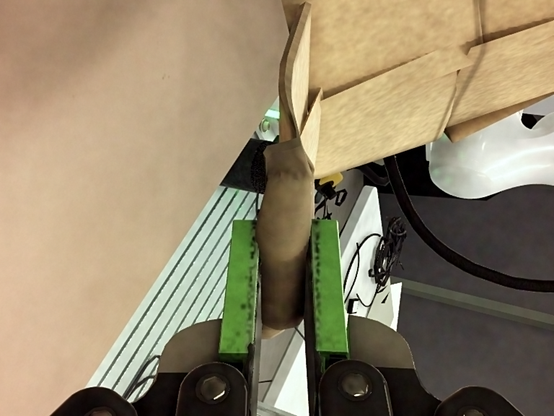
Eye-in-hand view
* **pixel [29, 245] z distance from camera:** 42.5 cm.
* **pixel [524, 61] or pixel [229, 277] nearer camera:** Pixel [229, 277].
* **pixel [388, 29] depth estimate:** 21.9 cm.
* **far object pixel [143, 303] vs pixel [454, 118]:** Pixel [143, 303].
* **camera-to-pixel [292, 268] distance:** 12.4 cm.
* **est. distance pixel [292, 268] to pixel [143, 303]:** 70.0 cm.
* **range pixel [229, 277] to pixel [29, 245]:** 35.1 cm.
